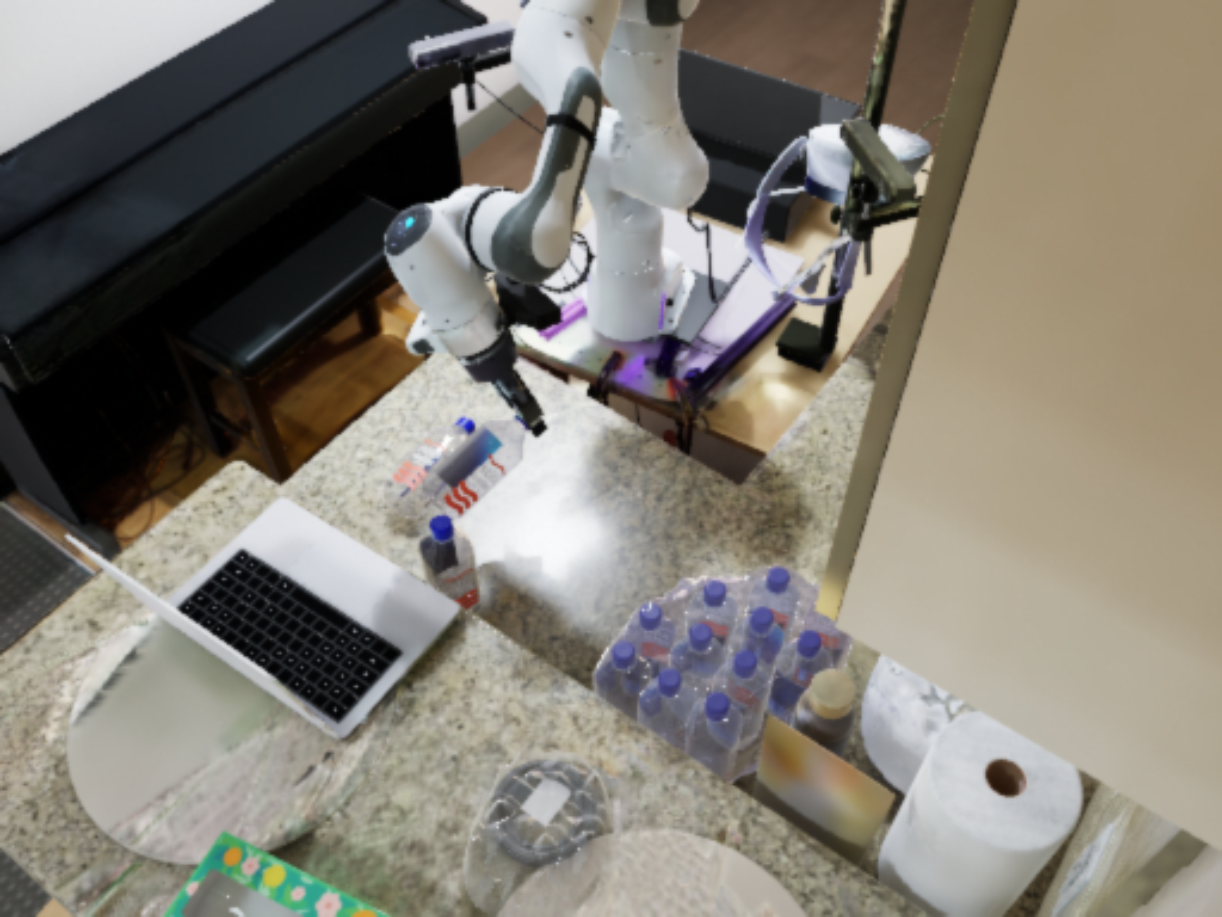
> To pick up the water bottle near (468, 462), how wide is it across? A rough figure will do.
Approx. 7 centimetres.
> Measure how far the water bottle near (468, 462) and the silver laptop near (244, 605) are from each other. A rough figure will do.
Approx. 34 centimetres.
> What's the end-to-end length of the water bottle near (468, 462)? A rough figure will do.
Approx. 16 centimetres.
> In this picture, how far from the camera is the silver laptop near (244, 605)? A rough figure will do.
Approx. 142 centimetres.
